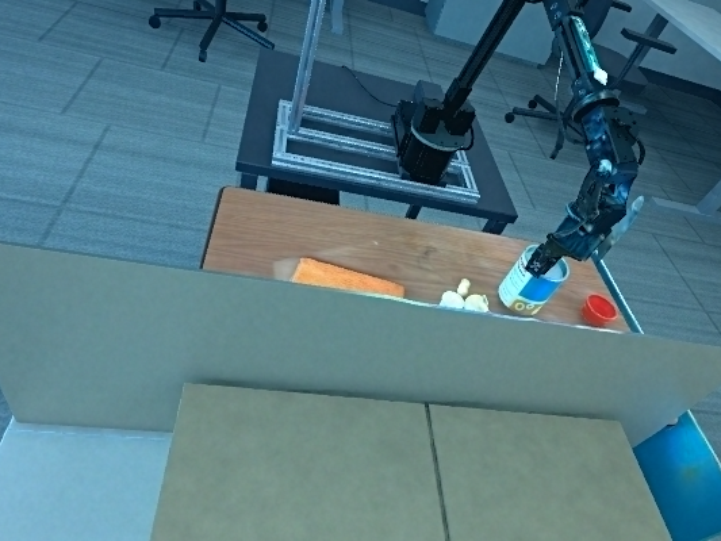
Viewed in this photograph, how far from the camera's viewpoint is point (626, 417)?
1.972 ft

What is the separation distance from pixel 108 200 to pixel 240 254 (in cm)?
118.6

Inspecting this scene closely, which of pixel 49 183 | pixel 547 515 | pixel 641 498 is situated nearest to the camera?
pixel 547 515

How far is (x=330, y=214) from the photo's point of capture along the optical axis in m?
0.748

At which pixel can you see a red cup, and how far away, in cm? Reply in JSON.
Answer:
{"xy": [599, 310], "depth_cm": 75.2}

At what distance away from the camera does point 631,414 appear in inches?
23.48

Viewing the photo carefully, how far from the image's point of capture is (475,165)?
1029 millimetres

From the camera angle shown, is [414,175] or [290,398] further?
[414,175]

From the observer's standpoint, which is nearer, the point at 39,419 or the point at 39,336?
the point at 39,336

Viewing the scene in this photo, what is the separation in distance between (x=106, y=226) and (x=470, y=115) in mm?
1204

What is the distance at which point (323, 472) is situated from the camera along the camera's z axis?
17.76 inches

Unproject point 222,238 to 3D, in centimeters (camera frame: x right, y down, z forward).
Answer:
(-18.2, -4.2, 65.3)

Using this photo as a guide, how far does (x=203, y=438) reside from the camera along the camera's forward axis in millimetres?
443

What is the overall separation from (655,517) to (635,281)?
1.832 metres

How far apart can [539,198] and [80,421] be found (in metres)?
2.242

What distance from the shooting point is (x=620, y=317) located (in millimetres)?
767

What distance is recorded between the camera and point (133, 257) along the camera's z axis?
1.476 m

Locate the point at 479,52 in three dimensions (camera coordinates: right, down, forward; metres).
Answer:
(0.174, -0.320, 0.719)
